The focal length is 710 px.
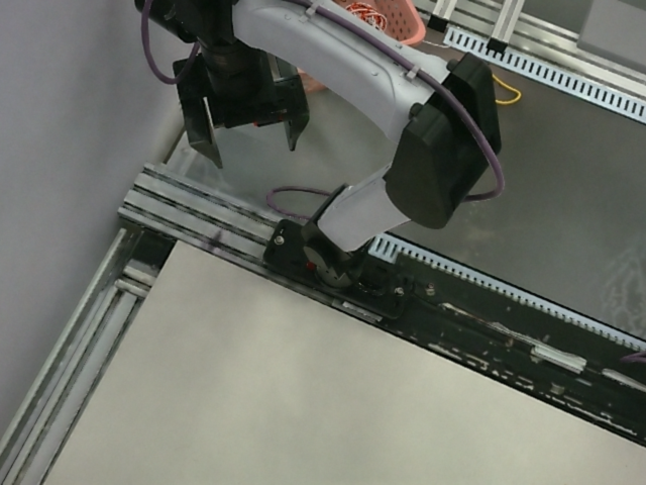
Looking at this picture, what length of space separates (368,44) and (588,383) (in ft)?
2.04

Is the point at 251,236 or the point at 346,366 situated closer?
the point at 346,366

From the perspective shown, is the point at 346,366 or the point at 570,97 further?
the point at 570,97

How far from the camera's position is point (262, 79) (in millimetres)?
751

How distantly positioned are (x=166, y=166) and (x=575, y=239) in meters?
0.60

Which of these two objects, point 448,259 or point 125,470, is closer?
point 125,470

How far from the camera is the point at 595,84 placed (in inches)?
45.20

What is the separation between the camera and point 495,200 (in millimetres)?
1058

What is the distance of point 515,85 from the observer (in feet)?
3.74

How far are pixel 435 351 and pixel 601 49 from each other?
581 millimetres

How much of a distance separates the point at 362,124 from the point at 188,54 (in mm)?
277

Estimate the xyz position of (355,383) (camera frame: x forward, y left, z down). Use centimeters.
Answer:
(93.6, -4.3, 18.5)

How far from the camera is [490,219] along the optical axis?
41.17 inches

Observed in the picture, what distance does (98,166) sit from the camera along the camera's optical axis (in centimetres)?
86.7

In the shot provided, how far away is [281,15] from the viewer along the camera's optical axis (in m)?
0.57

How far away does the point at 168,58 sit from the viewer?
0.95 m

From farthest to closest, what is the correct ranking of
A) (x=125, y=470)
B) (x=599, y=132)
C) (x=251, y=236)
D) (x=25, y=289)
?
(x=599, y=132) > (x=251, y=236) > (x=125, y=470) > (x=25, y=289)

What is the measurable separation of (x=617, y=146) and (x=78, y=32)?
2.677ft

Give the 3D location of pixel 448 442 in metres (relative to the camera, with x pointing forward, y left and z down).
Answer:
(0.921, -0.161, 0.256)

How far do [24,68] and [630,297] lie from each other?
2.747ft

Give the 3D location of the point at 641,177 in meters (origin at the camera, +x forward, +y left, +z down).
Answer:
(1.099, -0.485, -0.099)

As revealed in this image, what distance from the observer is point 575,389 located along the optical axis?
963 mm

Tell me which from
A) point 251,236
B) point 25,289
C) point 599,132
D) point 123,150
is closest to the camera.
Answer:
point 25,289
